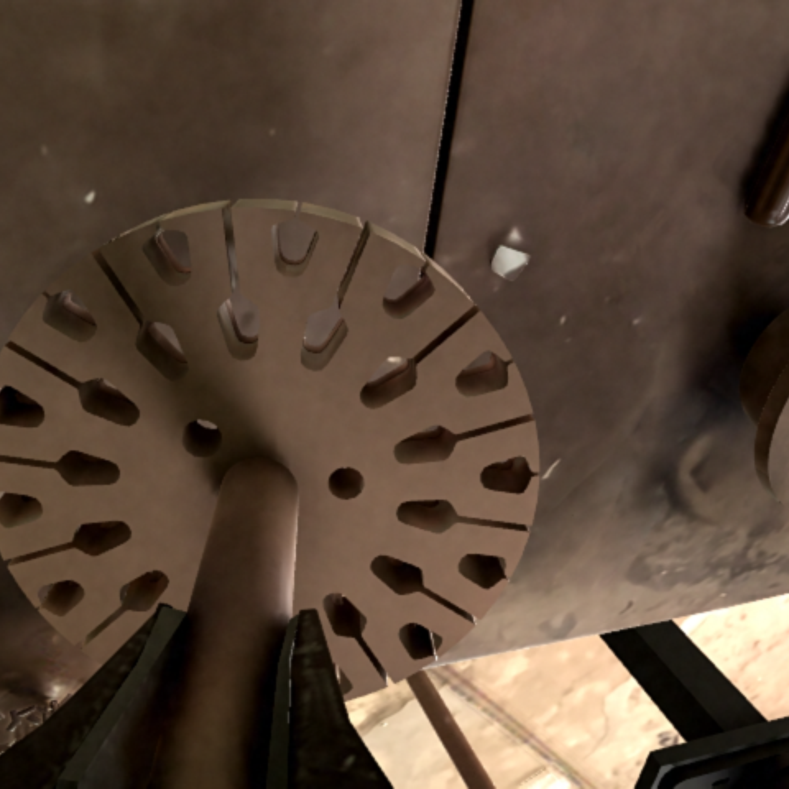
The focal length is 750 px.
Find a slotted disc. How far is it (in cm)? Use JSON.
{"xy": [260, 510], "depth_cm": 14.4}
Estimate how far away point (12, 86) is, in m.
0.21
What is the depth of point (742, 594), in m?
0.45
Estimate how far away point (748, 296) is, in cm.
33.3
